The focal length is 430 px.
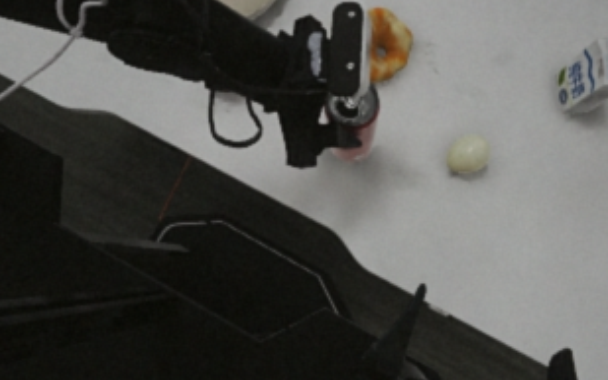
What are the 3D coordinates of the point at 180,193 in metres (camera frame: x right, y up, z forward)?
(-0.347, -0.007, 1.395)

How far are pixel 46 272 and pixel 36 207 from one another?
0.271ft

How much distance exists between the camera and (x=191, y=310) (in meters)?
0.574

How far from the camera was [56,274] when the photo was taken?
60.0 cm

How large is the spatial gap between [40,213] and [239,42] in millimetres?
427

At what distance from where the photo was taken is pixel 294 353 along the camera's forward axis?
55.2 cm

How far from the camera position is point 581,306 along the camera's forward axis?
525mm

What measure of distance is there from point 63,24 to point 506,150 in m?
0.519

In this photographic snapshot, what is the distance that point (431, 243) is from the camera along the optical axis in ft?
1.841

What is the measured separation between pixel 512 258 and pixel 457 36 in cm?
33.2

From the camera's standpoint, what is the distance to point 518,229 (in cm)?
55.1

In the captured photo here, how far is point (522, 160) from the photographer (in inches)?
22.26

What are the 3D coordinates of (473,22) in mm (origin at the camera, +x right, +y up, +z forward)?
(260, 254, 608)

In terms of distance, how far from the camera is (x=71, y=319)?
37.2 centimetres

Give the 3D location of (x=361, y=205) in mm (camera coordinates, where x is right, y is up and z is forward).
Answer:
(83, -20, 580)

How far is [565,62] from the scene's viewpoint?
1.911 feet

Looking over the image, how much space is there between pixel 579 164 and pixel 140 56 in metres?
0.560
